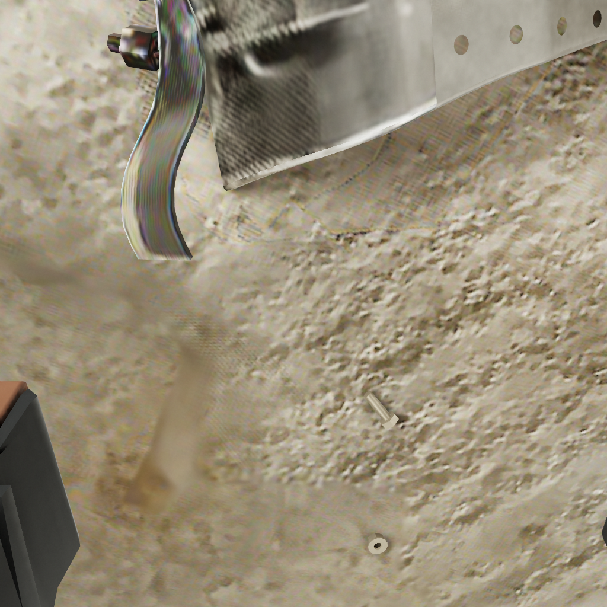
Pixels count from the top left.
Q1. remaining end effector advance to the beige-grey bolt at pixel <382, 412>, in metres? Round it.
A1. 0.26 m.

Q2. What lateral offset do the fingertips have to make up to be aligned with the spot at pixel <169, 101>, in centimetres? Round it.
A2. 6 cm to the left.

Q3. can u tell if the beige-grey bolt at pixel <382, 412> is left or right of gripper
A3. Right.

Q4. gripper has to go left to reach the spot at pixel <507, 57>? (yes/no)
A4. No.

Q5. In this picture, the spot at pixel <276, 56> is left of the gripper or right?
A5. Left.

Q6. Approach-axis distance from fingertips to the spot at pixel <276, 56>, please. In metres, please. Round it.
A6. 0.23 m.

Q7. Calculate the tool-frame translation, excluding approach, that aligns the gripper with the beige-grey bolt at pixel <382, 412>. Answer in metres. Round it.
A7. 0.05 m to the right, 0.21 m down.

